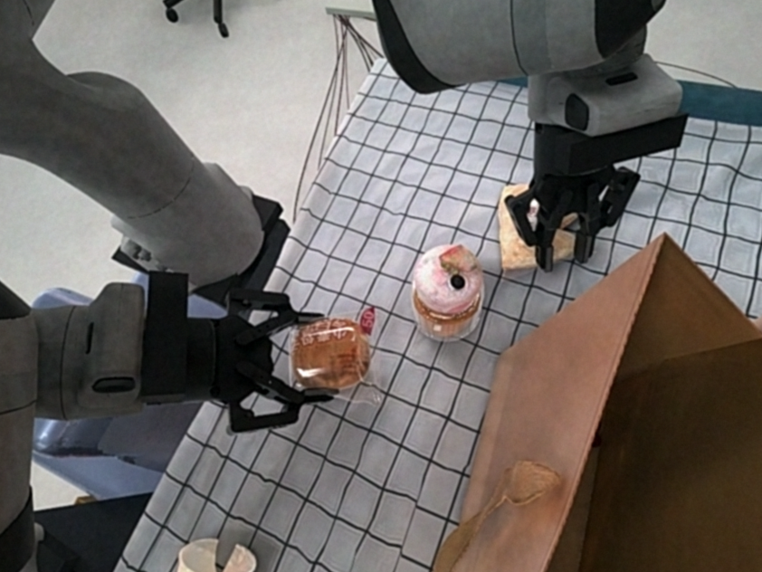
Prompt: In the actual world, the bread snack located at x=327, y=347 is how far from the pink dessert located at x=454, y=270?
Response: Roughly 14.8 centimeters.

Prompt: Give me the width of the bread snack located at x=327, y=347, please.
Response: Roughly 9.4 centimeters.

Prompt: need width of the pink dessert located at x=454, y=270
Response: Roughly 7.0 centimeters.

